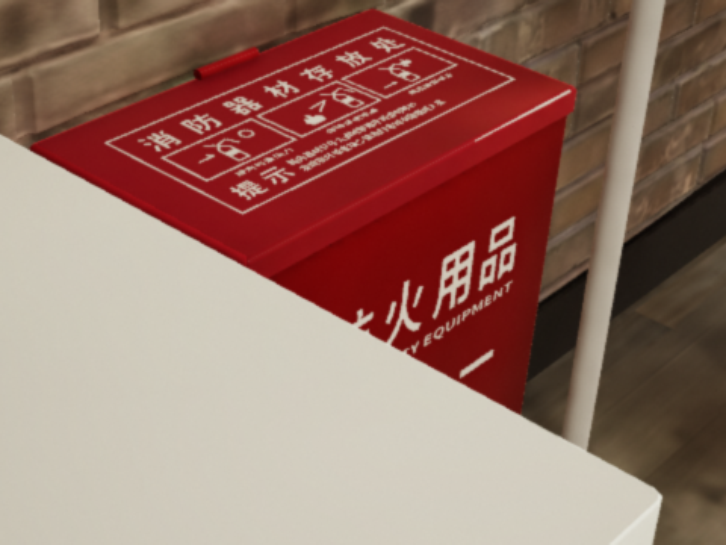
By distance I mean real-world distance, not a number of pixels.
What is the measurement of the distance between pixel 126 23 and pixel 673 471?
2.770 feet

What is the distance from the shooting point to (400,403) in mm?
405

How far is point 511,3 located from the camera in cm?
140.3

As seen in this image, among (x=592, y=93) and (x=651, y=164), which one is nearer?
(x=592, y=93)

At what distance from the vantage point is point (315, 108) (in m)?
1.059

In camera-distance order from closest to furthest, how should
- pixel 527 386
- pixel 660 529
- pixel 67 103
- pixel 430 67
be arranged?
1. pixel 67 103
2. pixel 430 67
3. pixel 660 529
4. pixel 527 386

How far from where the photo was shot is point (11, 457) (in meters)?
0.377

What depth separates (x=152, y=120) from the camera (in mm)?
1029

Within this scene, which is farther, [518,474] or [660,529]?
[660,529]

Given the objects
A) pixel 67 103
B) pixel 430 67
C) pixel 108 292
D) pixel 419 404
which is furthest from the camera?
pixel 430 67

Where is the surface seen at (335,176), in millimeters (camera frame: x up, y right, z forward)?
(63, -18, 976)

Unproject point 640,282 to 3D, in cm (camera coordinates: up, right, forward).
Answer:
(-1.2, 34.7, 185.8)

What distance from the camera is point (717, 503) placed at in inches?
61.20

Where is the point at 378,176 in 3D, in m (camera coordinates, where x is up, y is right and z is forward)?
(0.063, 0.010, 0.980)

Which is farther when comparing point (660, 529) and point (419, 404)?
point (660, 529)

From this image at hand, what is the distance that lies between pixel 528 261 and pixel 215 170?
0.308 metres

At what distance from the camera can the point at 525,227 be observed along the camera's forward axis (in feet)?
3.764

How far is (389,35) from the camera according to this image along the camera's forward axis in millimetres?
1174

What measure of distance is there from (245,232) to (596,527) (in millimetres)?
566

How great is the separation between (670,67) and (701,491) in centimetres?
48.8

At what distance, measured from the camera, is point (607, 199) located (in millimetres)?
1421

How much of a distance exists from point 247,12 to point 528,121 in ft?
0.748

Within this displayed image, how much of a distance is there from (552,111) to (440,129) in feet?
0.342
